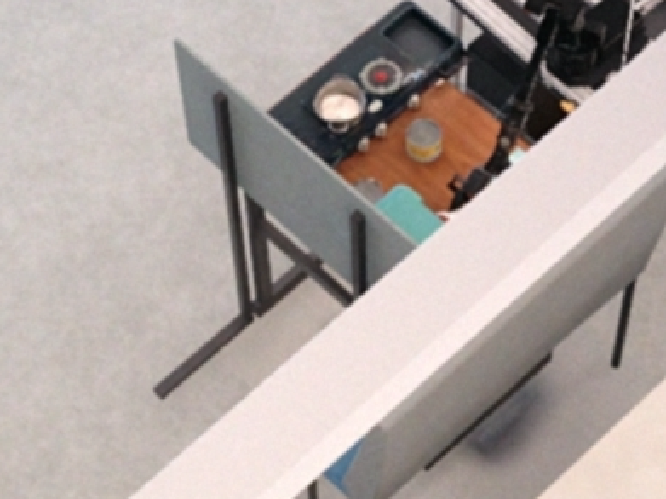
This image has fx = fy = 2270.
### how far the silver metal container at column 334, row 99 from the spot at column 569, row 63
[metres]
0.46 m

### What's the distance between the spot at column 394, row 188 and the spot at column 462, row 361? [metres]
0.42 m

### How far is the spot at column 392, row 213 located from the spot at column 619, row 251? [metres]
0.43 m

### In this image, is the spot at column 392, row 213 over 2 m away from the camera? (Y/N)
Y

